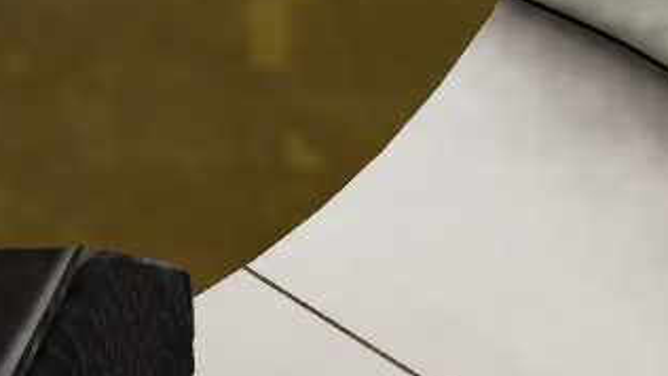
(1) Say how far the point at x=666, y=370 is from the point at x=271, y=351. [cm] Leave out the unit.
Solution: 10.2
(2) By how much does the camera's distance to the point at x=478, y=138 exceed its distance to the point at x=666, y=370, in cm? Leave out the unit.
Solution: 8.0
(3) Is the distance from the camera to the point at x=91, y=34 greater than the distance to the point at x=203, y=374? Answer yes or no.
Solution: No
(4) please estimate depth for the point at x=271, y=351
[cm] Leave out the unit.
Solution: 31.2
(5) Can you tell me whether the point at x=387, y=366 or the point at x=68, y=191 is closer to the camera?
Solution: point at x=68, y=191
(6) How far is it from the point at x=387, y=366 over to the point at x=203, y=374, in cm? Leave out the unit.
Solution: 4.4
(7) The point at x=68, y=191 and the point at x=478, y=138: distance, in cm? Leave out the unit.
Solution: 26.9
